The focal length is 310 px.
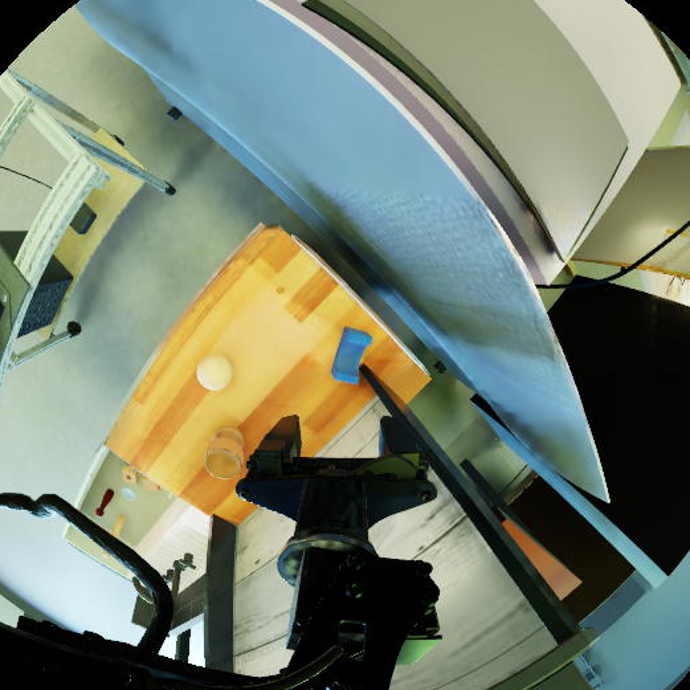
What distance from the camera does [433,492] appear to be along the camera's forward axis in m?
0.138

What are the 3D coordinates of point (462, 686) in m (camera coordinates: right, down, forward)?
(0.069, 0.201, 0.095)

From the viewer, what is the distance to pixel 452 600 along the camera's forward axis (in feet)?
0.496

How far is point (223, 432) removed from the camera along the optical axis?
37.5 centimetres

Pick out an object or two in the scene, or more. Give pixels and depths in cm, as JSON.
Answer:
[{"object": "blue block", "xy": [347, 343], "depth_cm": 36.9}, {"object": "pale wooden ball", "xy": [207, 372], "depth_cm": 31.9}, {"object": "pale wooden goblet", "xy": [225, 443], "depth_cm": 34.1}]

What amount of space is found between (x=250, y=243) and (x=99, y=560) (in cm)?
70.1

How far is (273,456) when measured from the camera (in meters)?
0.152

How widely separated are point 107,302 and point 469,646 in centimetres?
107.9

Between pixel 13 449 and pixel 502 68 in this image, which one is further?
pixel 13 449

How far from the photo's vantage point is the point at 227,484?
1.334 feet

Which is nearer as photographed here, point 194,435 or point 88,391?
point 194,435

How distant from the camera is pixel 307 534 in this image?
96mm

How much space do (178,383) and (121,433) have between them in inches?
5.15

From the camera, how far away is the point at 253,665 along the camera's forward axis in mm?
193

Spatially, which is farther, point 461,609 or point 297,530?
point 461,609

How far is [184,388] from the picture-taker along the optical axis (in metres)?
0.358

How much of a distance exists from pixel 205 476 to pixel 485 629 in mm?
400

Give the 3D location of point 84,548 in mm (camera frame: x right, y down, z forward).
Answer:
(-555, 412, 394)
